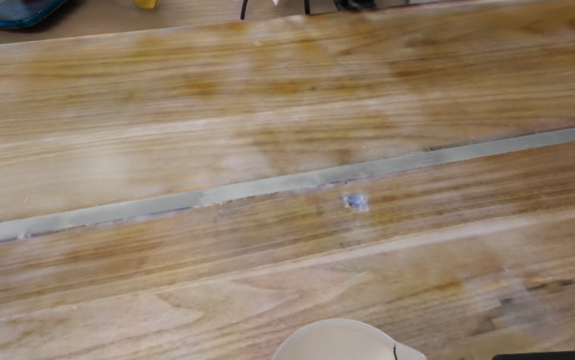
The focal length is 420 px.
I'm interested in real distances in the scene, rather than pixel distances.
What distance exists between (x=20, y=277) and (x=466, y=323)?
0.335 meters

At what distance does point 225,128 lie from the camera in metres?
0.423

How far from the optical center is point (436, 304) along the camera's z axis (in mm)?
317

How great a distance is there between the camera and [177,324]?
30.4 centimetres

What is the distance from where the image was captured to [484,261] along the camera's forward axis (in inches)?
13.38

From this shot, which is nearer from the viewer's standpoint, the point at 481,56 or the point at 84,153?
the point at 84,153

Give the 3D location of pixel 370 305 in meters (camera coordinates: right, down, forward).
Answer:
(0.062, 0.093, 0.316)

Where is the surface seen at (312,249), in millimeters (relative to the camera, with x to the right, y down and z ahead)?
(20, 56, 343)

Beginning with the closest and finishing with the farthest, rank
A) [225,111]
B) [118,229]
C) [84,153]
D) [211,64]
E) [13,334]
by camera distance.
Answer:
[13,334]
[118,229]
[84,153]
[225,111]
[211,64]

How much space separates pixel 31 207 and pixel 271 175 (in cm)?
20.7

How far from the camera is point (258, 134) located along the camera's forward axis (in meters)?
0.419

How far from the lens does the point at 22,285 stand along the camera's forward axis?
0.319 metres

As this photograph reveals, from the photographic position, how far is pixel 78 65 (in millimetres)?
477

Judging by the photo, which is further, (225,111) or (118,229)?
(225,111)

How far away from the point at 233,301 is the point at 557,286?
249 millimetres

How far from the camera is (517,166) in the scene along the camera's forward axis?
0.401 m

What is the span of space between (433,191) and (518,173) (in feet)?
0.287

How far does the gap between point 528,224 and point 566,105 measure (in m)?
0.176

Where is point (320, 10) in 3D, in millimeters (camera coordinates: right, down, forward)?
(48, -250, 626)

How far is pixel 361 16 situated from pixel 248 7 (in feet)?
0.582

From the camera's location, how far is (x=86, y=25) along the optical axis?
59.0 centimetres

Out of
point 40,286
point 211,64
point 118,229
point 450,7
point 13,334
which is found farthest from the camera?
point 450,7
